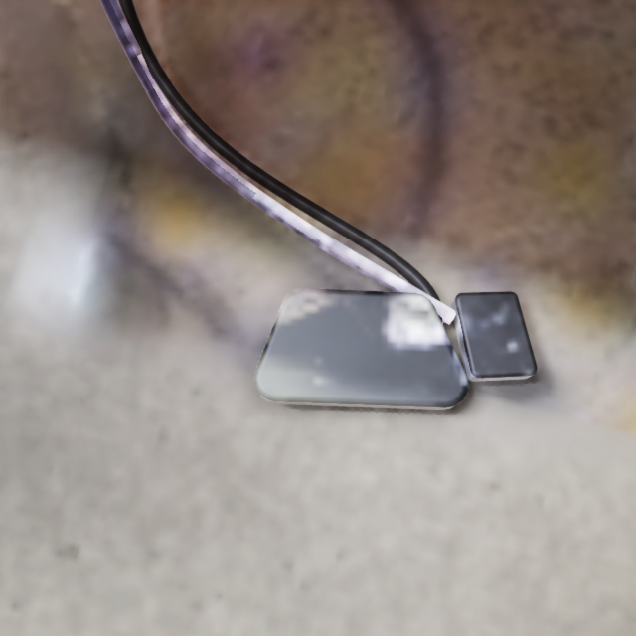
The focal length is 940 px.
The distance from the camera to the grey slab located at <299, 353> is 49 centimetres.
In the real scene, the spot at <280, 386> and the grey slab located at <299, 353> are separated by 2 centimetres, point to point.
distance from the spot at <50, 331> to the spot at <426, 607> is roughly 25 centimetres
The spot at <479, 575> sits 50 centimetres from the camera.
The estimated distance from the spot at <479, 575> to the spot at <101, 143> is 32 centimetres.
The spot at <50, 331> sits 52 centimetres from the camera.
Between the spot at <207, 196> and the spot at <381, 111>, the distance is 11 centimetres.
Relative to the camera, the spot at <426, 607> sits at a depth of 49 centimetres.
